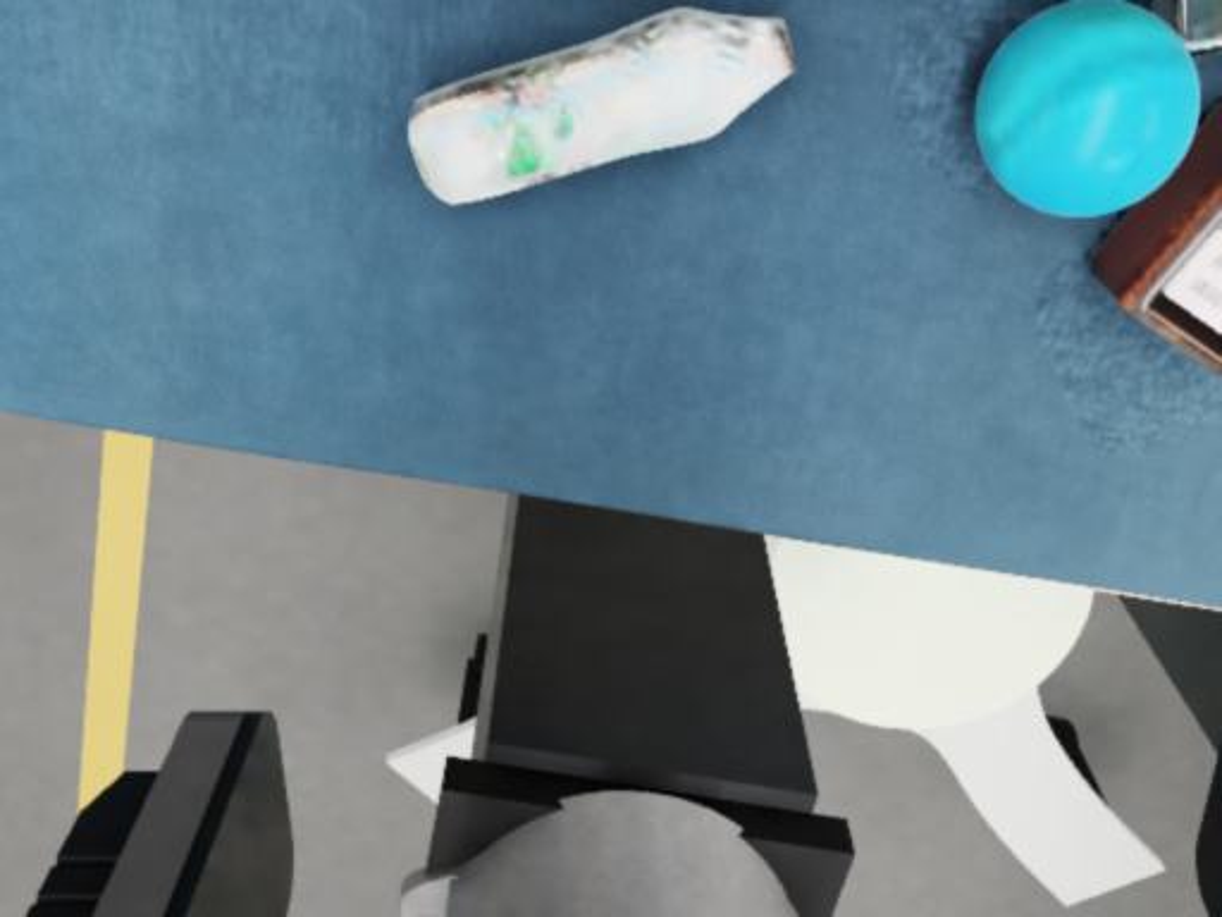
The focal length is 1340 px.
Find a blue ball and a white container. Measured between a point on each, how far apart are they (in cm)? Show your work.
Blue ball: at (1094, 137), depth ≈ 37.4 cm
White container: at (449, 130), depth ≈ 40.6 cm
Difference across the image ≈ 18.4 cm
Depth difference = 40.6 - 37.4 = 3.2 cm
Distance = √(difference across the image² + depth difference²) = √(18.4² + 3.2²) = 18.7 cm
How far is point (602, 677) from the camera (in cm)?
60.4
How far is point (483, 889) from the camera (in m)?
0.53
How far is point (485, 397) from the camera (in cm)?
47.8
